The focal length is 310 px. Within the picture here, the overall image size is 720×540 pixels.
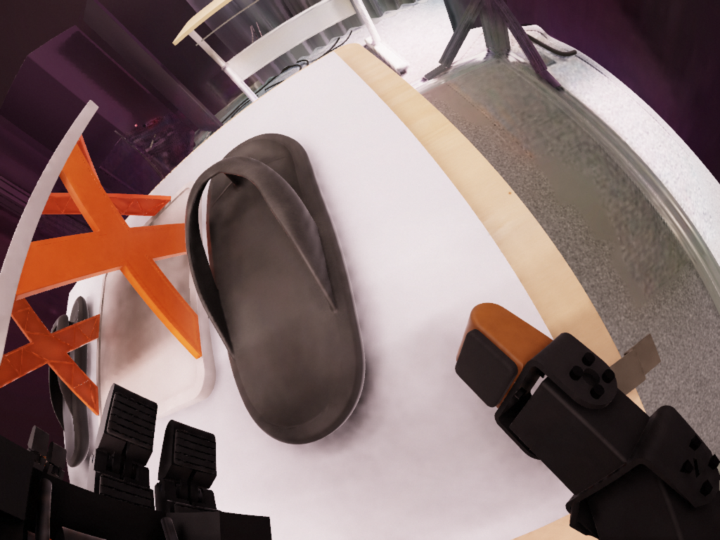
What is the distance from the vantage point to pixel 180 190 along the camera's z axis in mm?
336

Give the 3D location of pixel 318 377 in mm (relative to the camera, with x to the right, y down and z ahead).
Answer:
(-22, 57, 160)

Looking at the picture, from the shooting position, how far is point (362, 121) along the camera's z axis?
0.26m

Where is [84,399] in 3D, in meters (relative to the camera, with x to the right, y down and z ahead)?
(-0.336, 0.158, 0.253)

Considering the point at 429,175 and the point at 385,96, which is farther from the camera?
the point at 385,96

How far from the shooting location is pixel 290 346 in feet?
0.57

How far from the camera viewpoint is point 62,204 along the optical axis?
0.27 meters

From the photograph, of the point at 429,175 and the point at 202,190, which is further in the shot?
the point at 202,190

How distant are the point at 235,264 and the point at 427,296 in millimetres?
142

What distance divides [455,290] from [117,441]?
18.4 cm

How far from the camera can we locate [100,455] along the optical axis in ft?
0.25

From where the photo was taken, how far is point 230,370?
217mm

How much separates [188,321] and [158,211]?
0.686 feet

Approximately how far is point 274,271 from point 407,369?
105 millimetres

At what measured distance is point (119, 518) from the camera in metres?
0.02

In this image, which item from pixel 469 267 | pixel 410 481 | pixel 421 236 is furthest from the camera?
pixel 421 236

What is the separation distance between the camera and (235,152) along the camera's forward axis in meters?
0.29

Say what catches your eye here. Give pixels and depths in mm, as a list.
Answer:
- flip flop (286, 296): 188 mm
